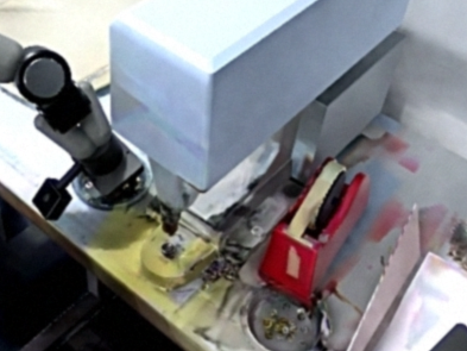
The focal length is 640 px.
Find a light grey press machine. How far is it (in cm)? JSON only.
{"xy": [240, 137], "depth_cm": 65.0}
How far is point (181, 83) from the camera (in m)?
0.575
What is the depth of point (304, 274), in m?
0.792
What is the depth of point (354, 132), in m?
1.013
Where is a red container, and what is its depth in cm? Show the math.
Location: (324, 230)
Edge pixels: (280, 281), (345, 176)
Size in pixels = √((345 − 280)² + (281 − 176)²) = 123 px
Actual size ≈ 16.2 cm
Distance = focal length × actual size ÷ size in pixels = 640 × 16.2 ÷ 123 = 84.3 cm
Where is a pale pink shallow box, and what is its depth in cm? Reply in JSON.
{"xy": [408, 251], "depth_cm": 84.6}
